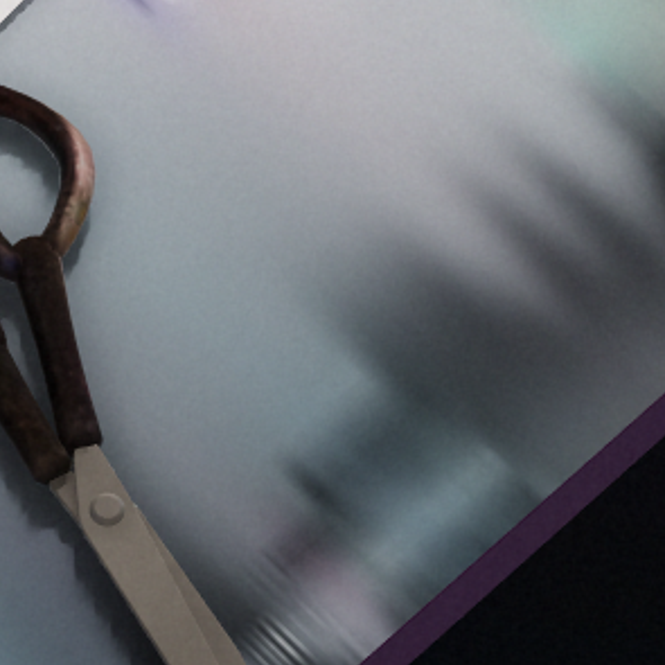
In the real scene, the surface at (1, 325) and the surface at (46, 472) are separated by 43 mm, point to point.
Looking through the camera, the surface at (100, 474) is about 941 mm away.
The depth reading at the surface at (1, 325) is 958 mm.
